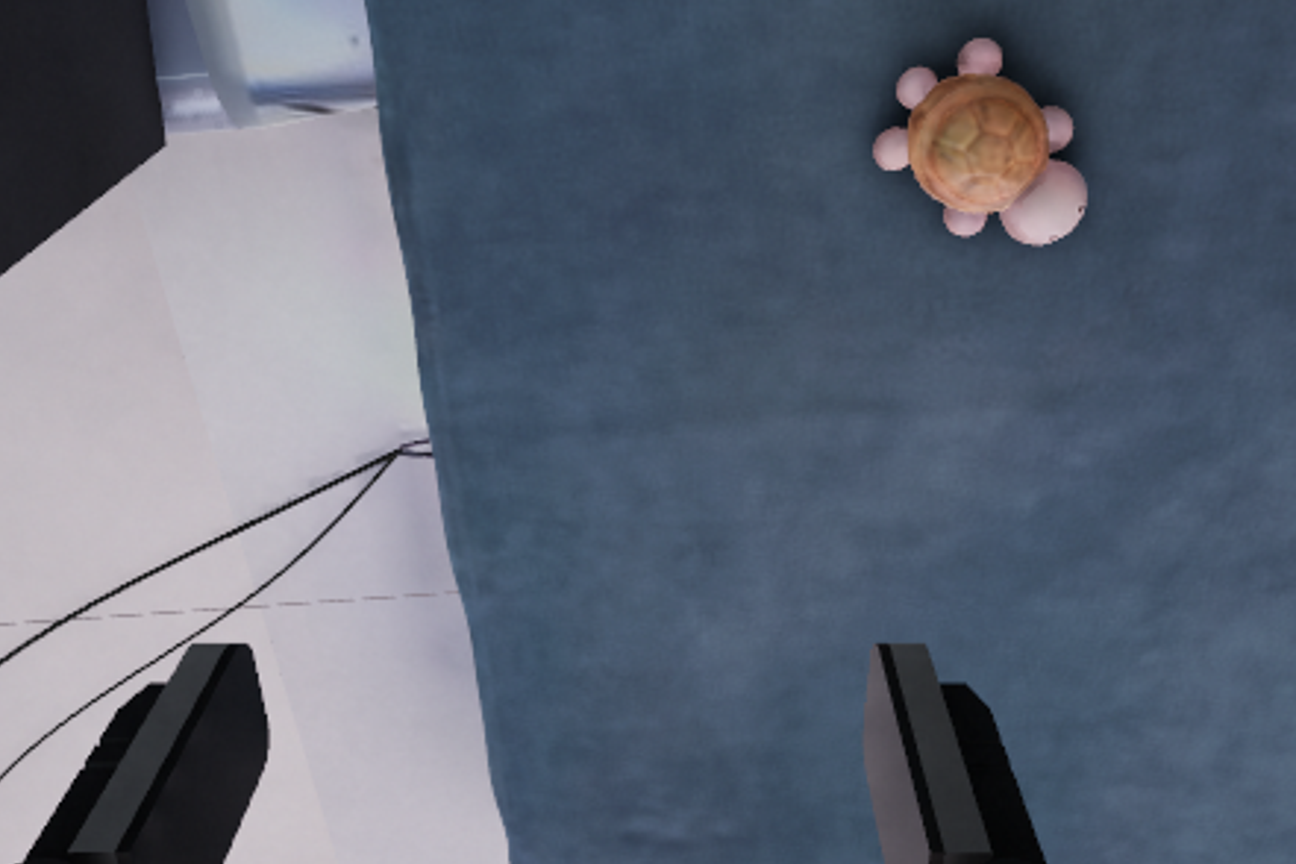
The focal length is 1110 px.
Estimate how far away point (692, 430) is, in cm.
47.8
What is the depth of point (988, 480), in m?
0.50
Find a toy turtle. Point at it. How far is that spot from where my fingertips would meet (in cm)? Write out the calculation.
Where the fingertips would meet: pixel (567, 663), depth ≈ 16.2 cm
Toy turtle: pixel (965, 151), depth ≈ 39.6 cm
Forward = object depth − fingertip depth = 39.6 − 16.2 = 23.4 cm
Right of the fingertips ≈ 12.0 cm
Down from the fingertips ≈ -12.7 cm
Total distance = √(forward² + right² + down²) = √(23.4² + 12.0² + (-12.7)²) = 29.2 cm
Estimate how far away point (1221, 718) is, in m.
0.57
